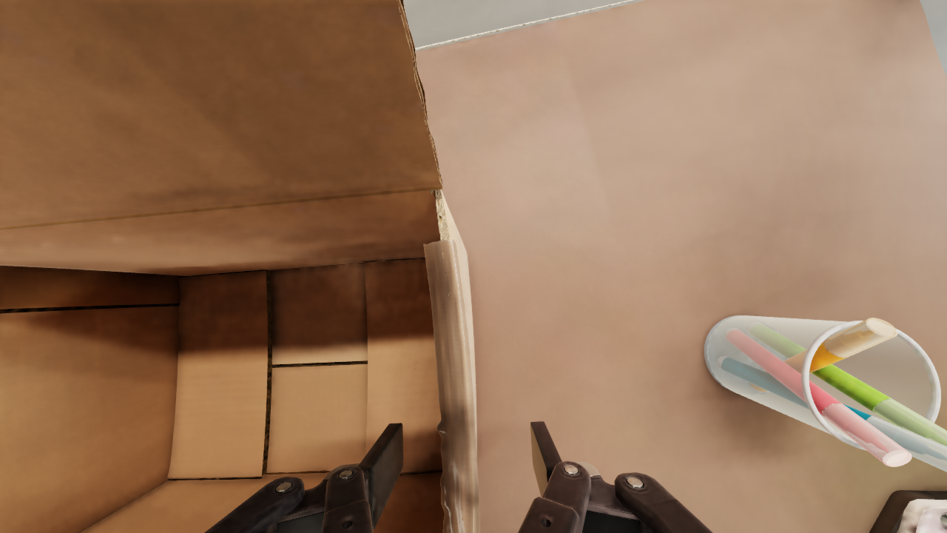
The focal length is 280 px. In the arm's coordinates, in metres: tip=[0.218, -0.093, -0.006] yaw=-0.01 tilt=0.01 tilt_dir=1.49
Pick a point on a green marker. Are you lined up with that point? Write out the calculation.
Green marker: pixel (865, 392)
Where the gripper would land: (474, 394)
Error right in the picture ≈ 0.293 m
Error up in the picture ≈ -0.011 m
Picture right, in the arm's axes = (cos(yaw), sin(yaw)) = (cos(-0.01), sin(-0.01)) = (1.000, -0.010)
Picture up, in the arm's axes = (-sin(yaw), cos(yaw)) = (0.010, 1.000)
Move = error right × picture right + error up × picture up = 0.293 × (1.000, -0.010) + (-0.011) × (0.010, 1.000) = (0.293, -0.014) m
Target = tip + move = (0.218, -0.093) + (0.293, -0.014) = (0.511, -0.107) m
Length of the move = √(0.293² + (-0.014)²) = 0.293 m
Lined up (within 0.02 m)? 0.293 ≥ 0.02, so no
